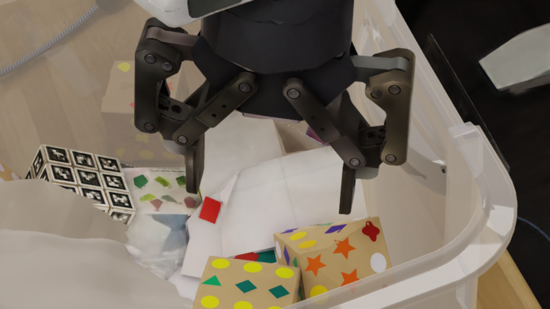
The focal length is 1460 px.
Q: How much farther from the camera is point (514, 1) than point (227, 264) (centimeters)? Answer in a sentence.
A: Point (514, 1) is 137.4 cm farther back.
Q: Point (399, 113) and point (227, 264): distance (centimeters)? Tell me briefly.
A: Around 18.0 cm, point to point.
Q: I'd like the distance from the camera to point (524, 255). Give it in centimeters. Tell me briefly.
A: 193.9 cm.
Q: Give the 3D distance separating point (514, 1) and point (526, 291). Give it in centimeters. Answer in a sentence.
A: That's roughly 126.8 cm.
